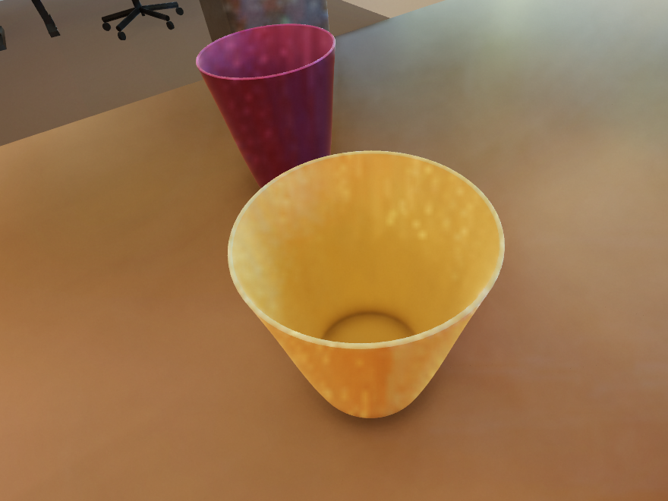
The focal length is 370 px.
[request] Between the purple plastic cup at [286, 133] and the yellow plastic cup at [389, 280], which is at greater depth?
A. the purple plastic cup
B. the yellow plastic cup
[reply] A
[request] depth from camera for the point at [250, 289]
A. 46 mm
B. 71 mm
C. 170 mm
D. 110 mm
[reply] D
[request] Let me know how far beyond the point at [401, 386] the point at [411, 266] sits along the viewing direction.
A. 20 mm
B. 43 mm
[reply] B
